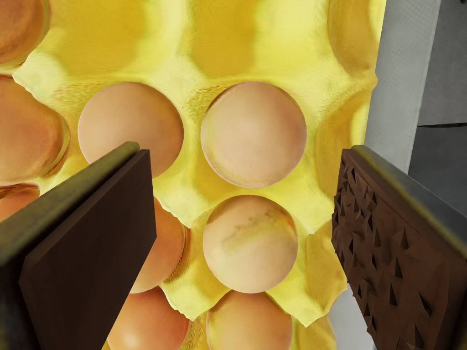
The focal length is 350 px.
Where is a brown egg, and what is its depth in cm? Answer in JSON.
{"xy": [262, 259], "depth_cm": 13.7}
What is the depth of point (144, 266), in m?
0.141
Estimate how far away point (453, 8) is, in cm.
54.1
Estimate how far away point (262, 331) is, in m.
0.154
